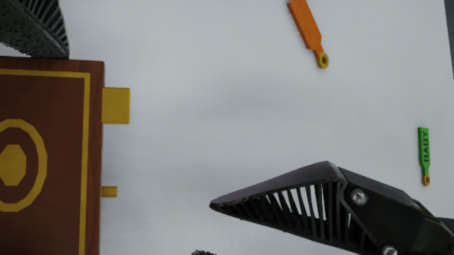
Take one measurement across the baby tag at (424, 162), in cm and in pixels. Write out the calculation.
Physical size ≈ 6.7 cm
Edge pixels: (422, 127), (426, 186)
Size in pixels = √((426 - 422)² + (186 - 127)²) = 59 px
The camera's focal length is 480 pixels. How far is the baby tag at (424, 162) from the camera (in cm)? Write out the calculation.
Depth = focal length × physical size / size in pixels = 480 × 6.7 / 59 = 54.5 cm
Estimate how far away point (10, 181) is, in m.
0.173
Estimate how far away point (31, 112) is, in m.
0.176
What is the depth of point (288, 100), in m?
0.378
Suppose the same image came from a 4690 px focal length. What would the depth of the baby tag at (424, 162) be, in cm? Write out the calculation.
Depth = focal length × physical size / size in pixels = 4690 × 6.7 / 59 = 532.6 cm
